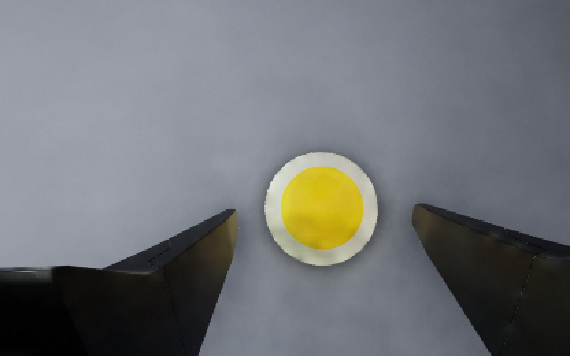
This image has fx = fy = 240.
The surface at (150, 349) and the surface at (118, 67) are 155 mm apart.
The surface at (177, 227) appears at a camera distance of 133 mm.
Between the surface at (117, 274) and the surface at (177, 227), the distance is 90 mm.
